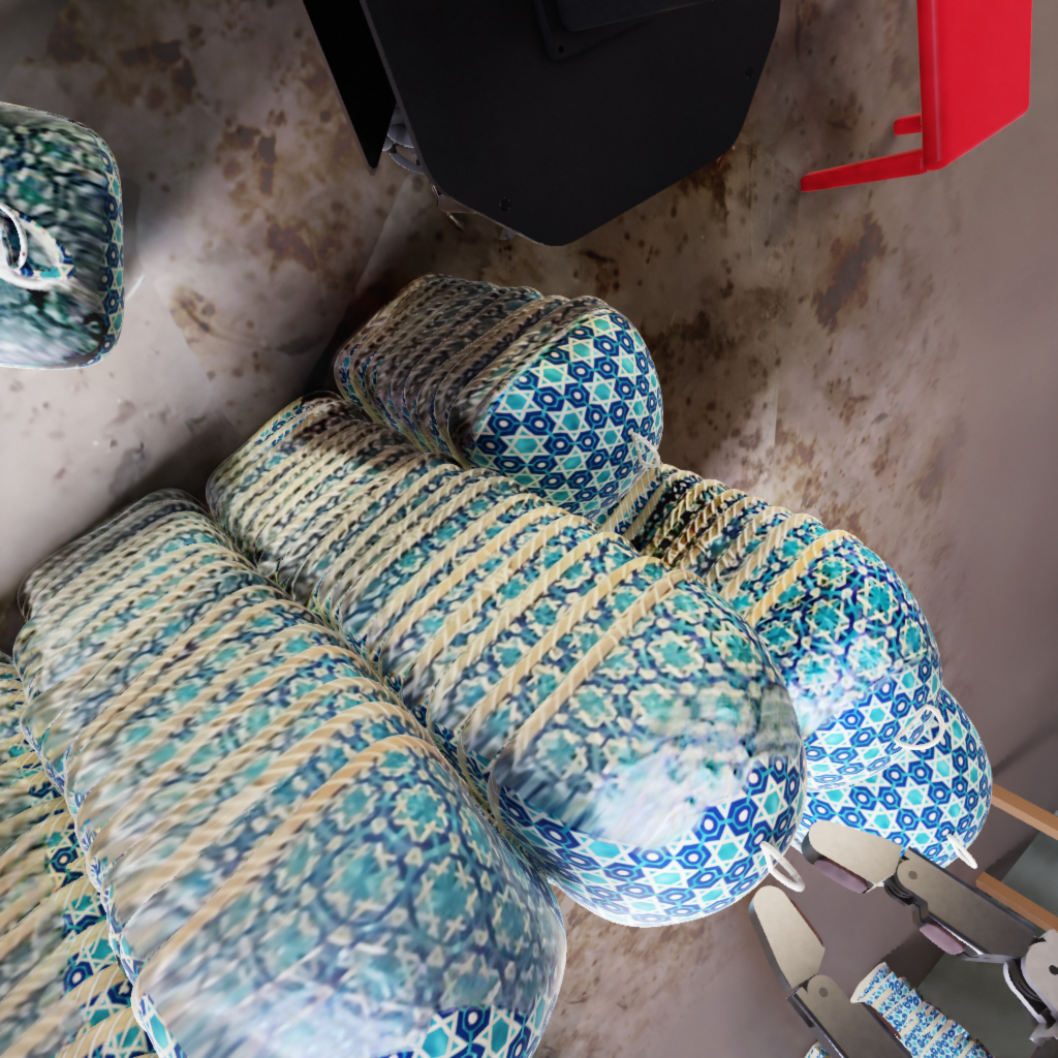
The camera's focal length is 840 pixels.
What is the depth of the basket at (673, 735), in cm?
53.6
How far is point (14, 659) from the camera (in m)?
0.81
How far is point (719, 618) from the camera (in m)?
0.56
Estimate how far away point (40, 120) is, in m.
0.64
